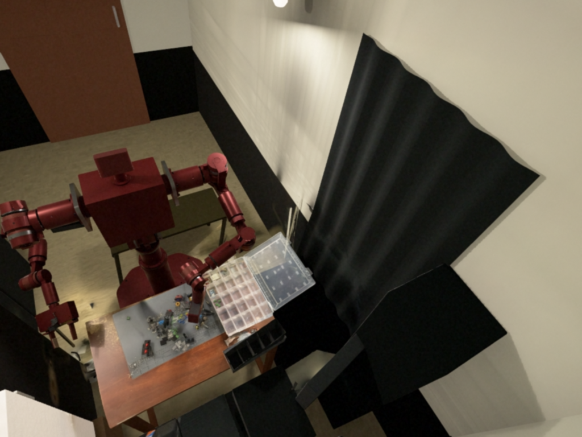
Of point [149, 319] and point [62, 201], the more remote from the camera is point [149, 319].
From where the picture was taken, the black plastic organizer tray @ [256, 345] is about 1.57 meters away.
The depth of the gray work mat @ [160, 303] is 1.63 meters.
